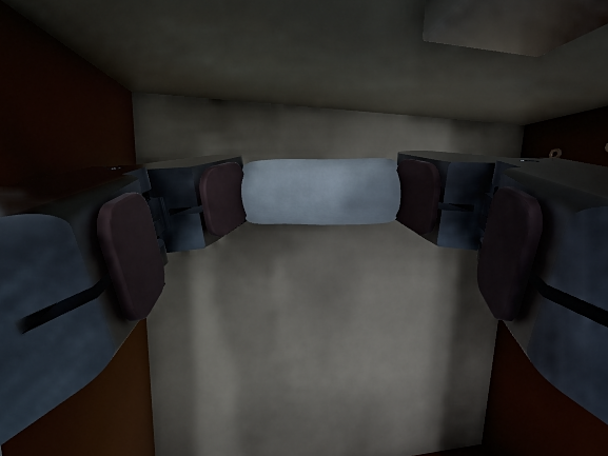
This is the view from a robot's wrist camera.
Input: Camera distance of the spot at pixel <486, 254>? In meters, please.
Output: 0.07 m.
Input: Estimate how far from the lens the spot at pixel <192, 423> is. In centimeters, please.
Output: 21 cm.
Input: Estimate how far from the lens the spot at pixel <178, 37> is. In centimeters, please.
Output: 10 cm.
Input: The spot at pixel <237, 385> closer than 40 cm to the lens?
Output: Yes.
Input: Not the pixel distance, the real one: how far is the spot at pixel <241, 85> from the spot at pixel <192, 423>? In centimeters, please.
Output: 24 cm.
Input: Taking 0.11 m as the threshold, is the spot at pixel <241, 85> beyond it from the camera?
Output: Yes.
